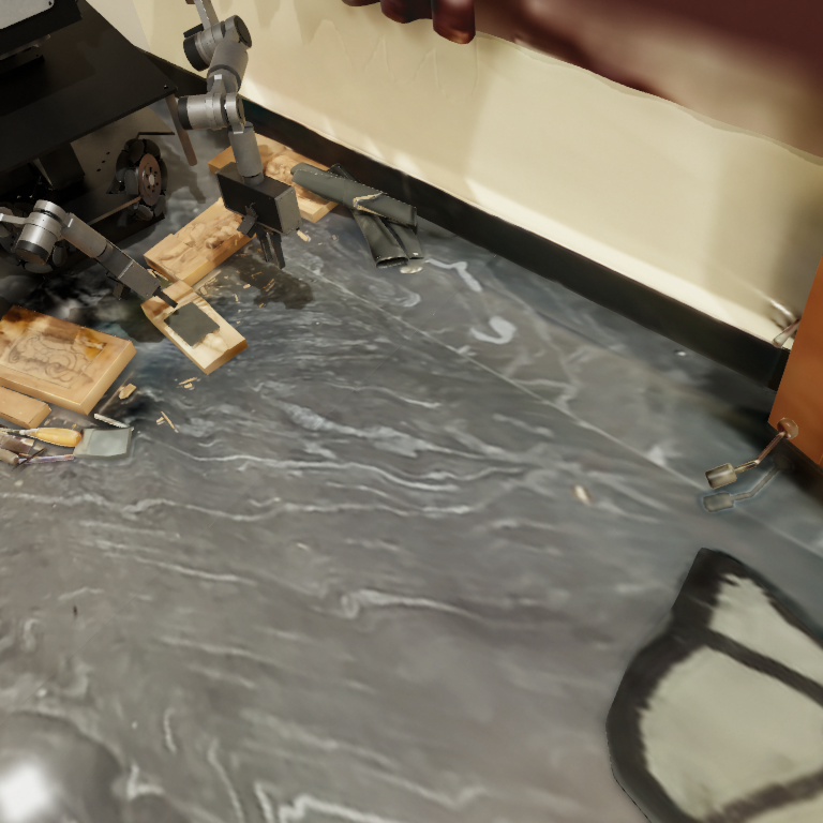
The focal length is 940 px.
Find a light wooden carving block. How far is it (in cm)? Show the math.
Pixel: (206, 358)
Edges: (175, 345), (211, 307)
Size in pixels = √((211 - 175)² + (345 - 307)²) = 52 px
True size ≈ 10.7 cm
Distance from the camera = focal length × true size / size in pixels = 940 × 10.7 / 52 = 193.4 cm
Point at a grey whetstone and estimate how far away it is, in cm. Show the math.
Pixel: (120, 440)
Edges: (78, 444), (130, 444)
Size in pixels = 130 - 78 = 52 px
True size ≈ 10.0 cm
Distance from the camera = focal length × true size / size in pixels = 940 × 10.0 / 52 = 180.8 cm
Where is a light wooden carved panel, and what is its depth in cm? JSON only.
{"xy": [78, 350], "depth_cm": 185.9}
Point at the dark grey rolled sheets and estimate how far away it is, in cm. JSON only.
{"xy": [357, 191], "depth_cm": 200.9}
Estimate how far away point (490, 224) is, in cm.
189.0
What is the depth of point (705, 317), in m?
1.652
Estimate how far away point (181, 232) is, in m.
2.062
